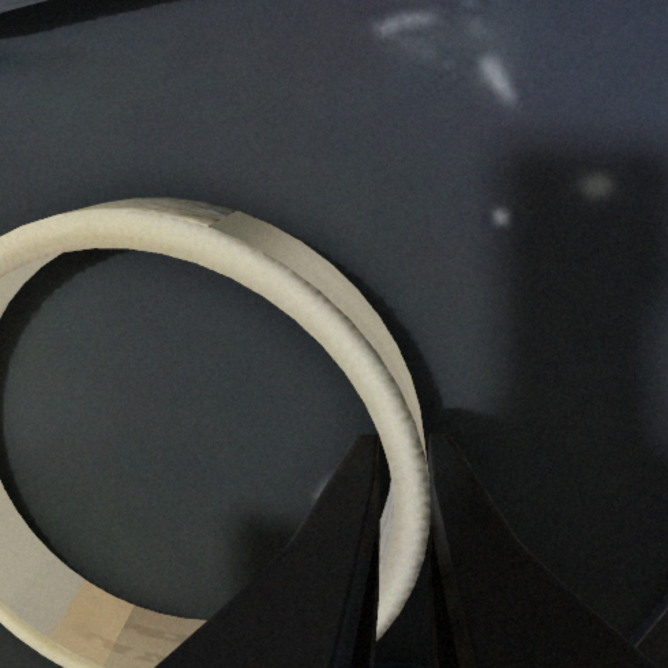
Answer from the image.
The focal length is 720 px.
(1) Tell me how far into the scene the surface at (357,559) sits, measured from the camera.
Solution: 7.1 centimetres.
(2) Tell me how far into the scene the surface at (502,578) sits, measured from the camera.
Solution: 6.5 centimetres.
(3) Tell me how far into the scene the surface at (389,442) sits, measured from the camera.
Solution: 9.9 centimetres.
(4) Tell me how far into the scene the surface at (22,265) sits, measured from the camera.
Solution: 9.6 centimetres.
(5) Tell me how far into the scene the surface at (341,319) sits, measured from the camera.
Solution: 9.5 centimetres.
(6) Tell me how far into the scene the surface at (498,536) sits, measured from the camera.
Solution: 7.3 centimetres.
